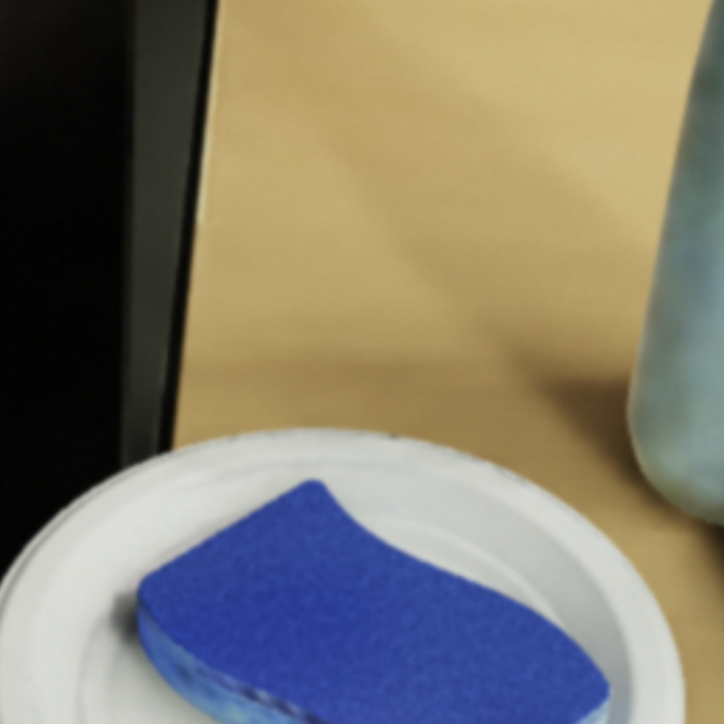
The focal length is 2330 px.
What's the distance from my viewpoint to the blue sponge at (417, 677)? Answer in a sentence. Its depth is about 22.2 inches.
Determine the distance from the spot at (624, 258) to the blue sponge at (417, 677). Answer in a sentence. They're about 8.7 inches apart.
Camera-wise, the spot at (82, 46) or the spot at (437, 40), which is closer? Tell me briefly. The spot at (437, 40), I think.
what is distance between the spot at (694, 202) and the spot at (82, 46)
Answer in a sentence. It comes to 23.2 inches.
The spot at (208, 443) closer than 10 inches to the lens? No
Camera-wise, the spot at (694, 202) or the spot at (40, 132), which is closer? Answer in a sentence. The spot at (694, 202) is closer.
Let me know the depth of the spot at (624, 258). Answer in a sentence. That's 29.2 inches.
